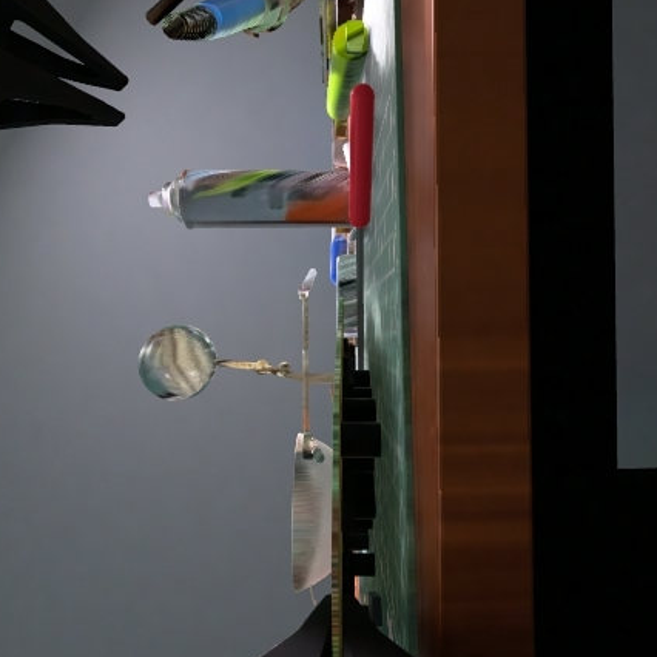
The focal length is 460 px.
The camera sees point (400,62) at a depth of 111 mm.
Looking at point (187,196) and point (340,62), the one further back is point (187,196).
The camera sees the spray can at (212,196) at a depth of 344 mm.
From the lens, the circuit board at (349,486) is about 152 mm away.
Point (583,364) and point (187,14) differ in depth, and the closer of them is point (187,14).
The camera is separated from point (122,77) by 260 mm.
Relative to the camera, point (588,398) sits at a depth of 687 mm.
